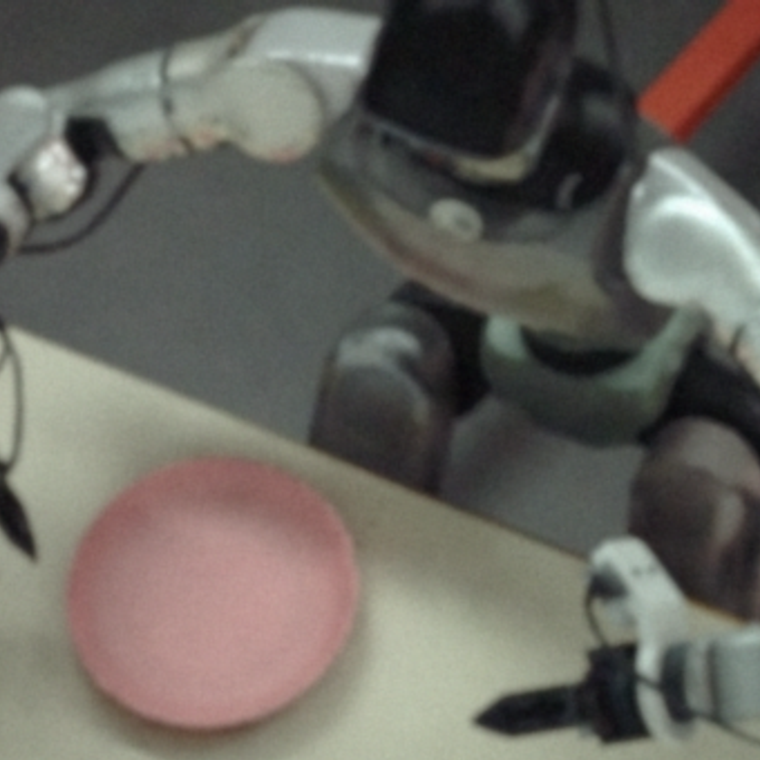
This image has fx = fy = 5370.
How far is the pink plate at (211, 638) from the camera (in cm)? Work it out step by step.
Physical size ≈ 19.4 cm
Edge pixels: (64, 591), (357, 591)
Apparent size = 357 - 64 = 293 px
Depth = focal length · physical size / apparent size = 5370 · 19.4 / 293 = 355.6 cm
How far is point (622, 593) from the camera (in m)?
3.16
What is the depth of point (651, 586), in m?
3.18
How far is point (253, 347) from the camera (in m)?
4.50
